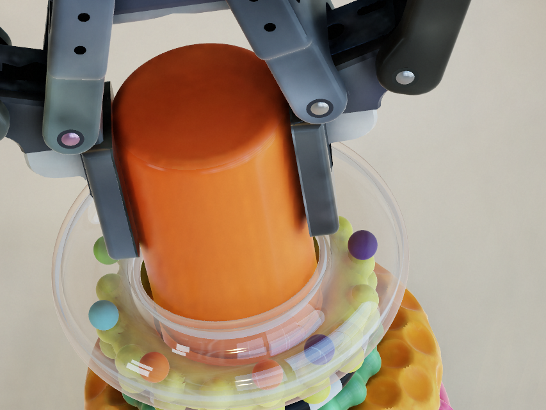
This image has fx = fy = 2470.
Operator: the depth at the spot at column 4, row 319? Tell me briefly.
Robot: The estimated depth of the spot at column 4, row 319 from the camera is 78.2 cm.
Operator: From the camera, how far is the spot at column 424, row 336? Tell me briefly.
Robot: The spot at column 424, row 336 lies at roughly 60.6 cm from the camera.
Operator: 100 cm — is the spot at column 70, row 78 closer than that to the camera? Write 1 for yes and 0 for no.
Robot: 1
